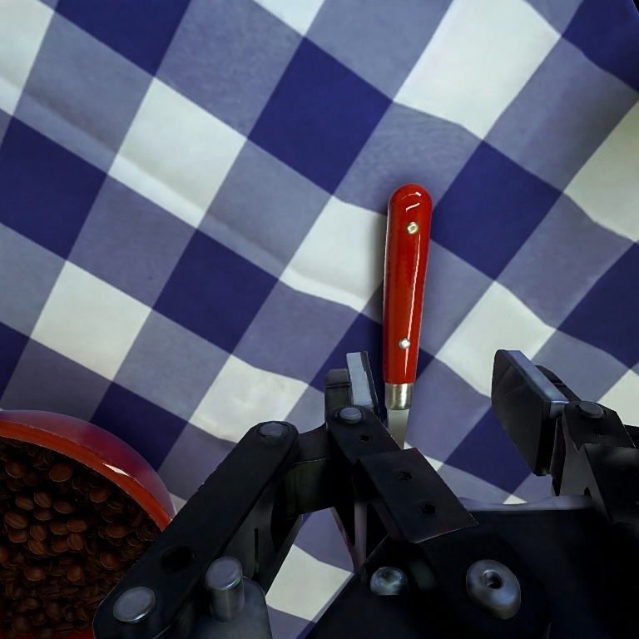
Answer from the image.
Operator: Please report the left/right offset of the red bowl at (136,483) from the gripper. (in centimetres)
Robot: Left 10.5 centimetres
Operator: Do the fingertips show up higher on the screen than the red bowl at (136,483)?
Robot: Yes
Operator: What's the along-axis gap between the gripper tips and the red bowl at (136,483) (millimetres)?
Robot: 14 millimetres
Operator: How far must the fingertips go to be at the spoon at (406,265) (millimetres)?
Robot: 60 millimetres
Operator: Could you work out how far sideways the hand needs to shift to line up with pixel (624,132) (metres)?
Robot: Right 0.085 metres
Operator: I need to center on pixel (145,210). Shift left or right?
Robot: Left
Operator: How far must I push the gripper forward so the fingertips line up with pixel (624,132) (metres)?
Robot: 0.065 metres
